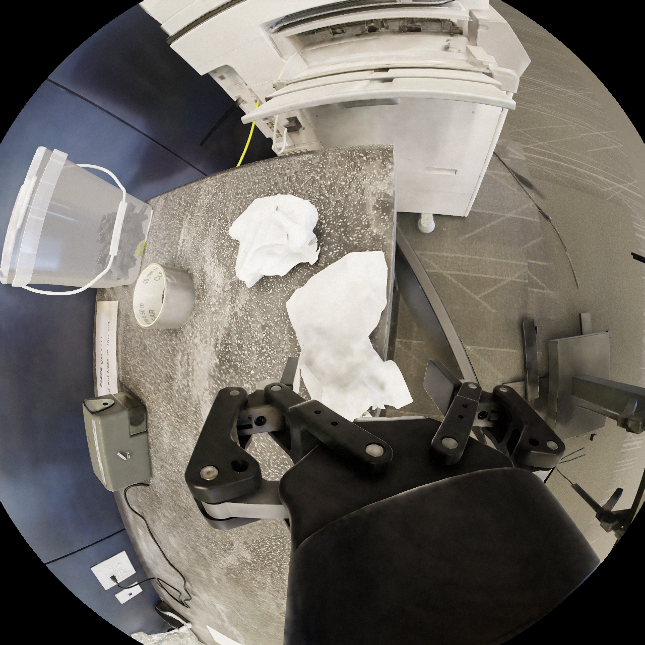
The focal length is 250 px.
Measure the grey tape roll at (154, 316) to the white crumpled tissue at (353, 376), straight line.
298 mm
Quick one: depth of the long paper strip at (109, 331)?
387 mm
How far away from the viewer does point (226, 303) sit?
283 mm
How far is the clear plastic bucket at (95, 245) from point (61, 370)?
336 mm
depth from camera for the white crumpled tissue at (353, 376)
160 mm
quick check: point (522, 461) or the grey box at (121, 455) closer to cam?
point (522, 461)
Measure how far the long paper strip at (109, 331) and the grey box at (121, 455) are from each other.
247 mm
Which of the grey tape roll at (154, 316) and point (505, 386) is the camera farther from?
the grey tape roll at (154, 316)
